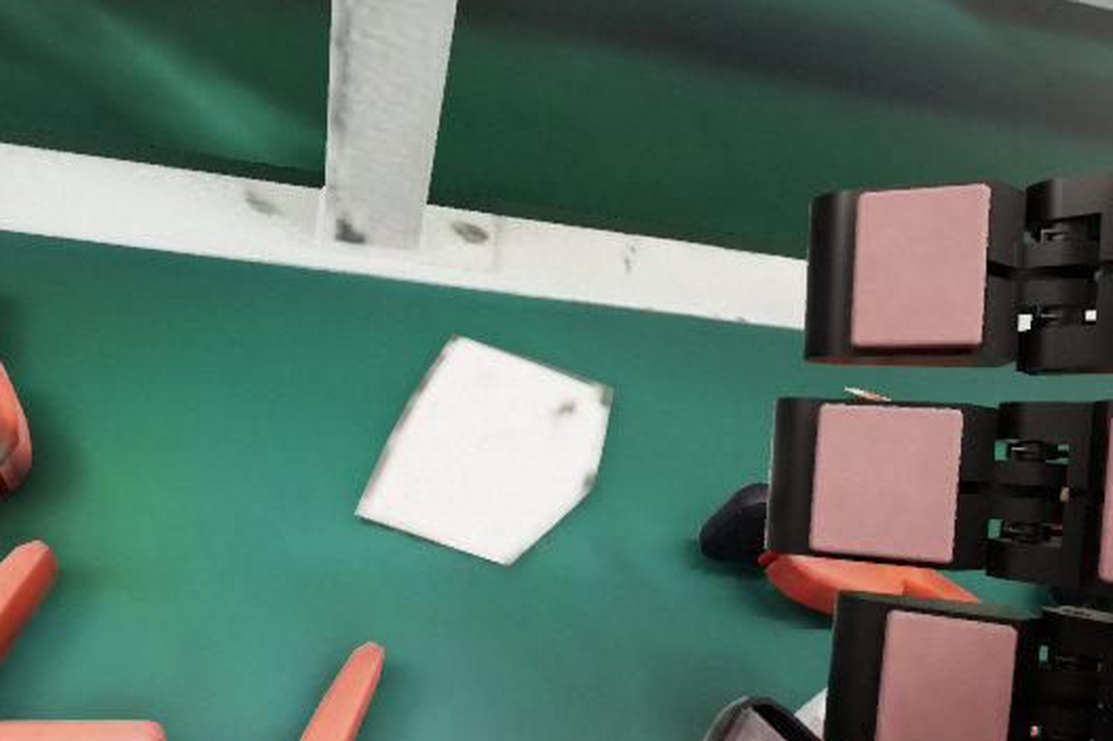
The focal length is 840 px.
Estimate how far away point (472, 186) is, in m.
0.345
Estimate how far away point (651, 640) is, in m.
0.243
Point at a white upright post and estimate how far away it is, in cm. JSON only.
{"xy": [389, 47], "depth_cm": 24.9}
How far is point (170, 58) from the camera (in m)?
0.351
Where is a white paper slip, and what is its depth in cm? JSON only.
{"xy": [503, 444], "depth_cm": 26.9}
